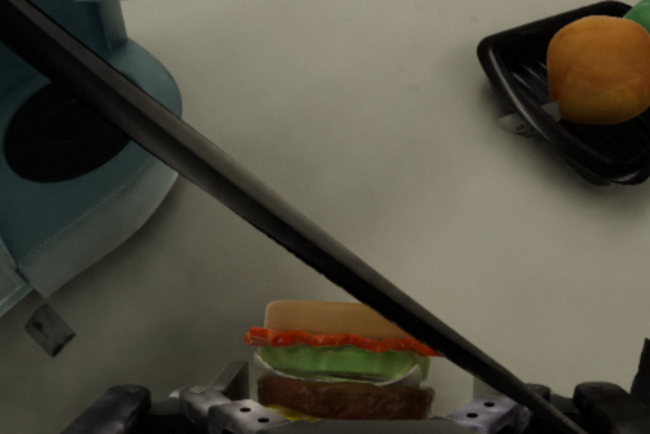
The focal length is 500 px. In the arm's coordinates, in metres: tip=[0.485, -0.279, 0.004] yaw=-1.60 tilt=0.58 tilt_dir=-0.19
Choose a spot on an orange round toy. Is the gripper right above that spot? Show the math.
Orange round toy: at (608, 73)
Going straight down, the gripper lands at: (358, 381)
Offset right in the picture ≈ 0.154 m
Offset up in the picture ≈ 0.168 m
Picture right, in the arm's axes = (cos(yaw), sin(yaw)) = (cos(-1.60), sin(-1.60)) = (-0.029, -1.000)
Picture up, in the arm's axes = (-sin(yaw), cos(yaw)) = (1.000, -0.029)
Move = offset right × picture right + offset up × picture up = 0.154 × (-0.029, -1.000) + 0.168 × (1.000, -0.029) = (0.164, -0.159) m
New position = tip + move = (0.485, -0.279) + (0.164, -0.159) = (0.649, -0.438) m
Length of the move = √(0.164² + (-0.159)²) = 0.228 m
Lined up (within 0.02 m)? 0.228 ≥ 0.02, so no
